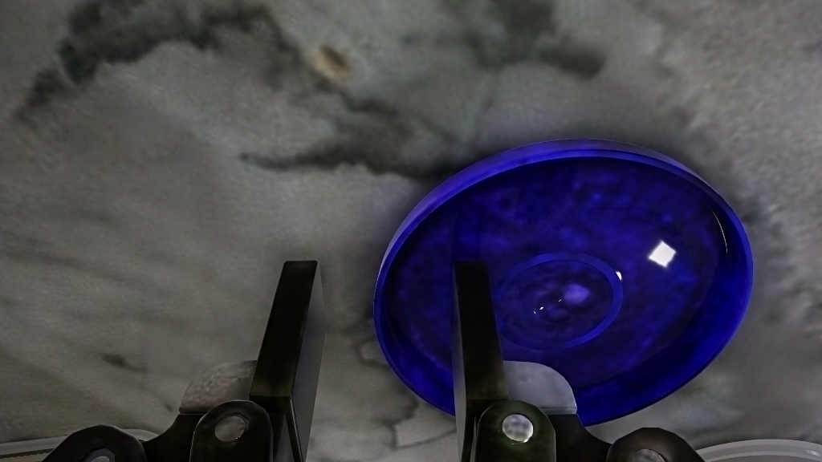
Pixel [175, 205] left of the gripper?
yes
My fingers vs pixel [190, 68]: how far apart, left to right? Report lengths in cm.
3.6 centimeters left
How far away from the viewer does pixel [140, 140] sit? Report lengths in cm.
around 12.8 centimeters
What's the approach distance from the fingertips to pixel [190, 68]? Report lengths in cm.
around 1.1 centimeters
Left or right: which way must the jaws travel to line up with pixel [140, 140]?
left
